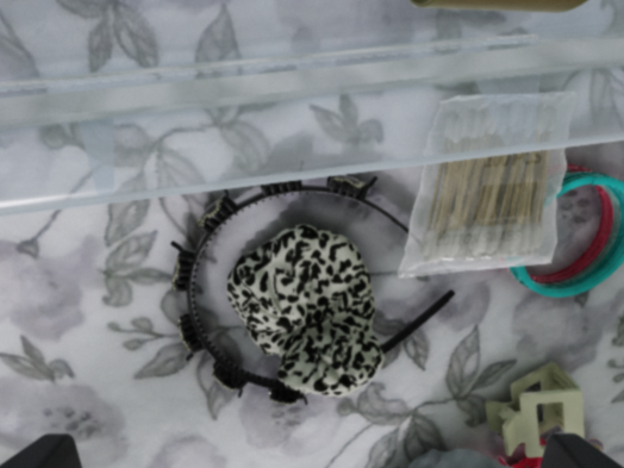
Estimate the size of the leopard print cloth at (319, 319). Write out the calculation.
Real size ≈ 8.1 cm
Edge pixels: (271, 238), (360, 388)
Size in pixels = sqrt((360 - 271)^2 + (388 - 238)^2) = 174 px
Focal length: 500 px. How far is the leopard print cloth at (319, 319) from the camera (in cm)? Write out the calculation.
Distance = focal length * real size / size in pixels = 500 * 8.1 / 174 = 23.3 cm
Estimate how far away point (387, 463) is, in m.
0.322
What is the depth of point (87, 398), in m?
0.270
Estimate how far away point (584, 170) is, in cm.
25.2
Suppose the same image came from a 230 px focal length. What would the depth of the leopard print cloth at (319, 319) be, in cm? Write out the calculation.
Distance = focal length * real size / size in pixels = 230 * 8.1 / 174 = 10.7 cm
